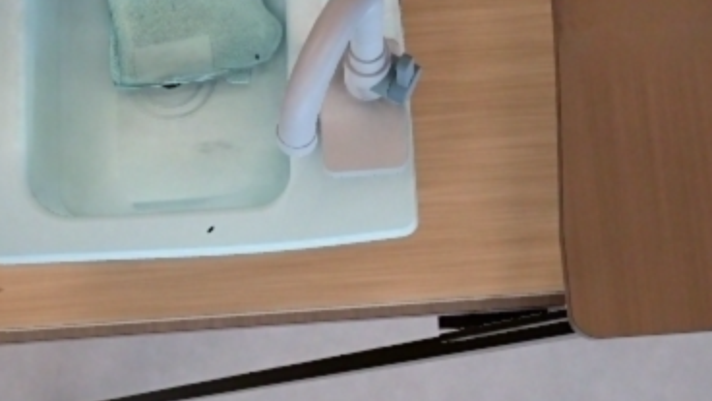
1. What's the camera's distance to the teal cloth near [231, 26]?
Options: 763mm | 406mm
763mm
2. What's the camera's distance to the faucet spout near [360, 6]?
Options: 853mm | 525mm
525mm
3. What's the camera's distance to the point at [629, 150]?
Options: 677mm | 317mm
677mm
